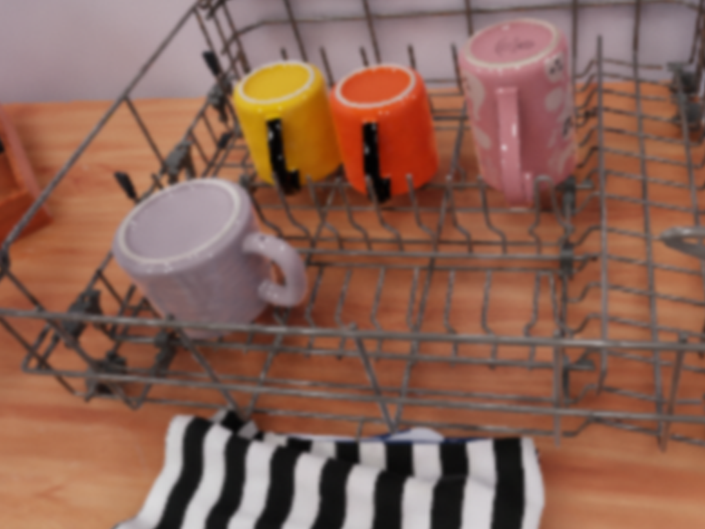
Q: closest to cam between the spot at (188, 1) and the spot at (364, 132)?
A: The spot at (364, 132).
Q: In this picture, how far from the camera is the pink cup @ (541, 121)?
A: 508 mm.
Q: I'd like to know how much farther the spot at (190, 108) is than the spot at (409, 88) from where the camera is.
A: 297 mm.
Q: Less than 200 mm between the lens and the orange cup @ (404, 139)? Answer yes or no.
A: No.
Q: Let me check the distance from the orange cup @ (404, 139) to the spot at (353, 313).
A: 154 mm.
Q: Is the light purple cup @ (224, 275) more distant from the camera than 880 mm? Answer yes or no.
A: No.
